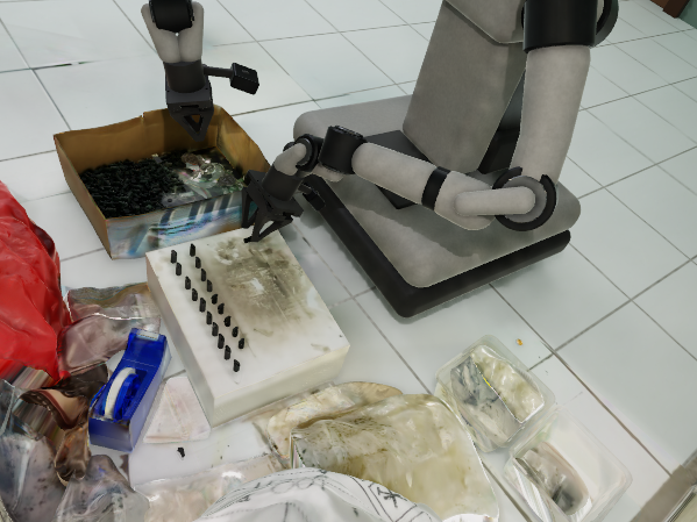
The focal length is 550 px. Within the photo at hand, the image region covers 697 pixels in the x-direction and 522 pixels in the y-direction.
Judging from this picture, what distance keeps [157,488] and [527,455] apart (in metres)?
0.580

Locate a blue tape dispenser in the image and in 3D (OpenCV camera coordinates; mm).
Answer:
[127,431], at (-307, 240, 780)

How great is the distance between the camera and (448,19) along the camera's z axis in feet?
3.080

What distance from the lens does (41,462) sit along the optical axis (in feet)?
2.507

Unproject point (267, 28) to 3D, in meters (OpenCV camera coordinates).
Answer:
(-0.247, -0.717, 1.756)

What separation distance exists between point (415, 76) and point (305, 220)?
0.794 metres

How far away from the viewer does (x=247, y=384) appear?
0.820m

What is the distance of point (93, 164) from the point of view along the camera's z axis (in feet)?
3.824

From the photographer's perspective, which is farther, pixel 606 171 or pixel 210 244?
pixel 606 171

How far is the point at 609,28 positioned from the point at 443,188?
32.0 centimetres

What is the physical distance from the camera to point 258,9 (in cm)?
182.5

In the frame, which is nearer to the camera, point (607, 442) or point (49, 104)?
point (607, 442)

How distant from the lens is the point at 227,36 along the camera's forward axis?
1.672 meters

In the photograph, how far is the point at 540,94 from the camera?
69.6 cm

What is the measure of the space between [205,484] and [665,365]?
0.967 m

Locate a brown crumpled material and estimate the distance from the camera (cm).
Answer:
(52, 420), 78.1 cm

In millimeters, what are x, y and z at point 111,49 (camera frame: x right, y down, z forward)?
(-614, -549, 1500)

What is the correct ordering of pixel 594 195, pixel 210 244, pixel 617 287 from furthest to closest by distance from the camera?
pixel 594 195
pixel 617 287
pixel 210 244

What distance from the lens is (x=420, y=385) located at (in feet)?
3.273
